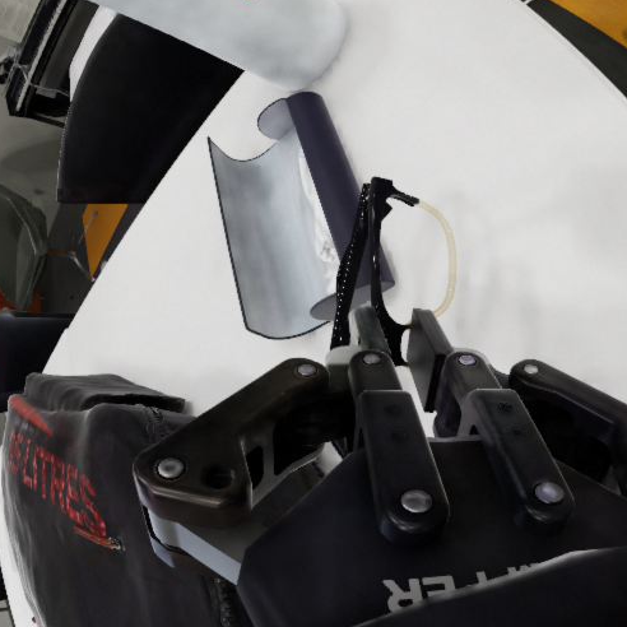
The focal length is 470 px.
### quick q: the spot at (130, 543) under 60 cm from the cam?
Yep

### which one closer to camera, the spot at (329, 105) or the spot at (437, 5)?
Should be the spot at (437, 5).

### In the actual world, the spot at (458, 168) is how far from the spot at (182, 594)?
approx 28 cm

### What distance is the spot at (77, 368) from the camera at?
67 cm, roughly.

